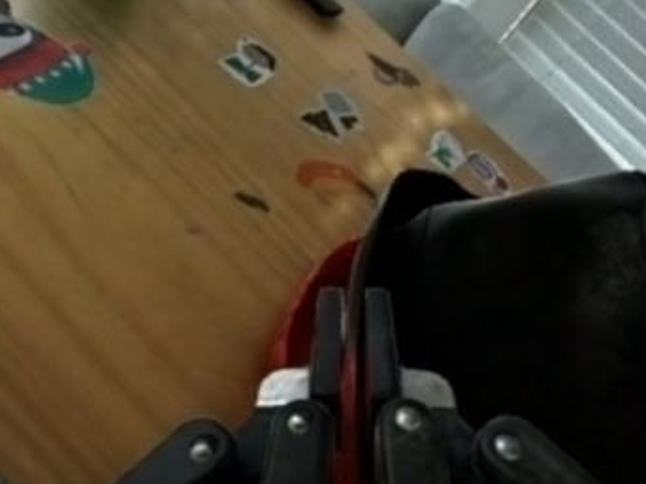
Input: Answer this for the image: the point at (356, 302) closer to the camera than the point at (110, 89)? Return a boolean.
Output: true
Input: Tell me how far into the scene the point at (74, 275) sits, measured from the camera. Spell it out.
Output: two hundred seven millimetres
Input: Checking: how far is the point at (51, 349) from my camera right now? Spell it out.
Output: one hundred eighty-six millimetres
